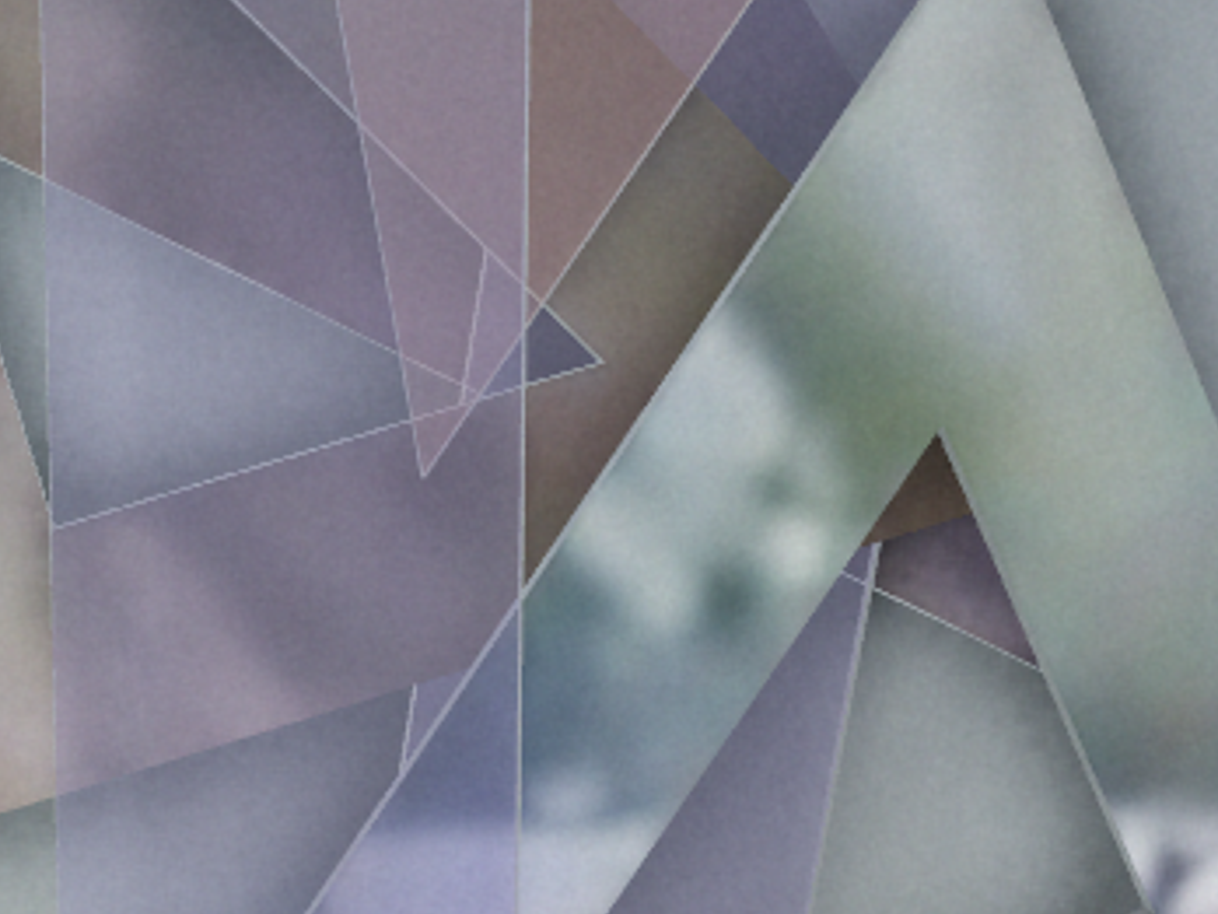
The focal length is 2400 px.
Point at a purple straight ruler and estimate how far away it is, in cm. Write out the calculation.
Location: (362, 530)
Endpoints: (52, 658), (520, 658)
Apparent size = 520 - 52 = 468 px
Real size: about 2.8 cm
Depth = focal length * real size / apparent size = 2400 * 2.8 / 468 = 14.4 cm
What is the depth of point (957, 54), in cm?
14.3
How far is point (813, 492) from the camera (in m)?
0.146
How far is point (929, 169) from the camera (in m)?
0.144
